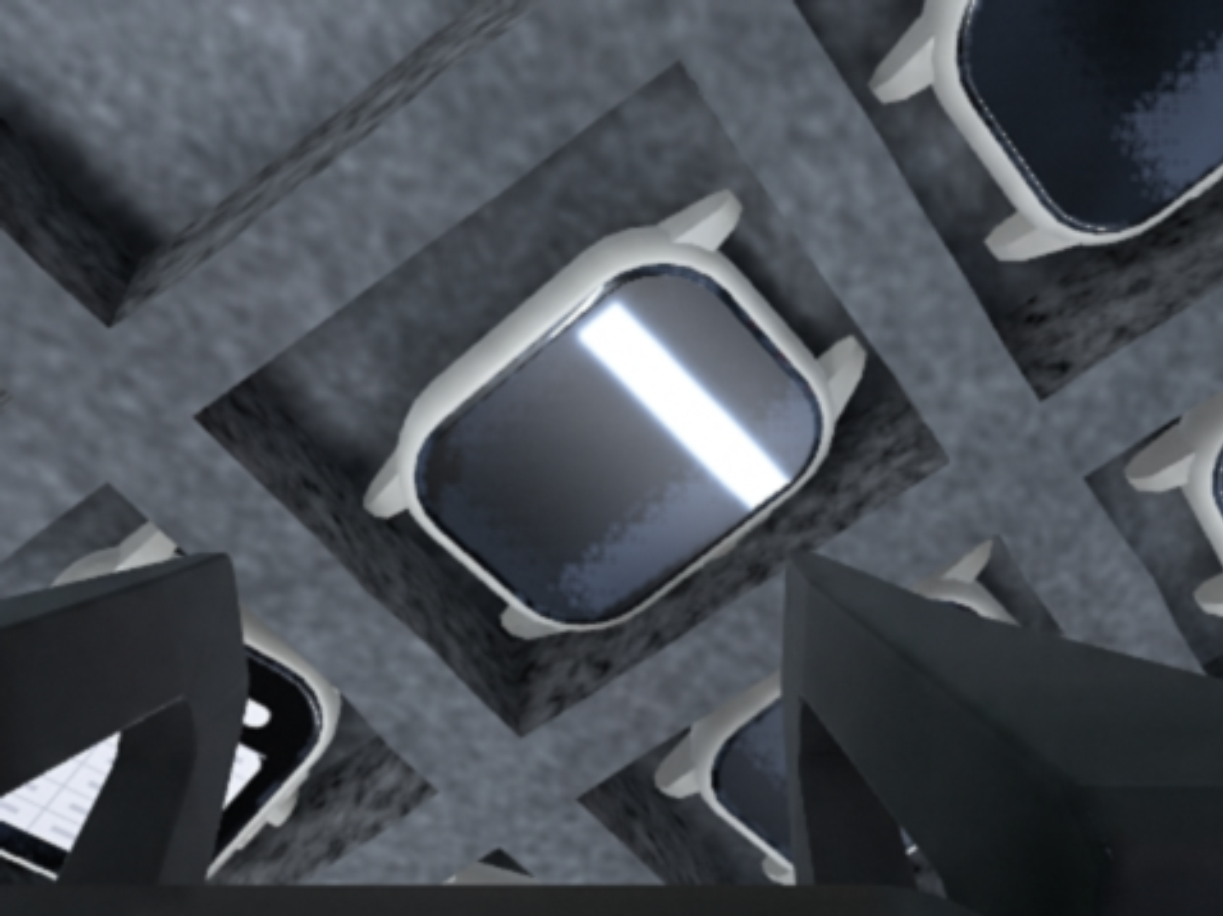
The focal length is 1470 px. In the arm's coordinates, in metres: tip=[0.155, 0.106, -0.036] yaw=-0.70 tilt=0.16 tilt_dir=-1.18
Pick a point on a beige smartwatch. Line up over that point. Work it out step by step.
Beige smartwatch: pixel (502, 466)
Going straight down, the gripper lands at: (490, 406)
Offset right in the image ≈ 0.001 m
Offset up in the image ≈ -0.008 m
Image right, in the arm's axes = (cos(yaw), sin(yaw)) = (cos(-0.70), sin(-0.70)) = (0.765, -0.644)
Image up, in the arm's axes = (-sin(yaw), cos(yaw)) = (0.644, 0.765)
Move = offset right × image right + offset up × image up = 0.001 × (0.765, -0.644) + (-0.008) × (0.644, 0.765) = (-0.004, -0.007) m
New position = tip + move = (0.155, 0.106) + (-0.004, -0.007) = (0.151, 0.099) m
Distance to move = √((-0.004)² + (-0.007)²) = 0.008 m
Lined up to begin with (within 0.02 m)? 0.008 < 0.02, so yes
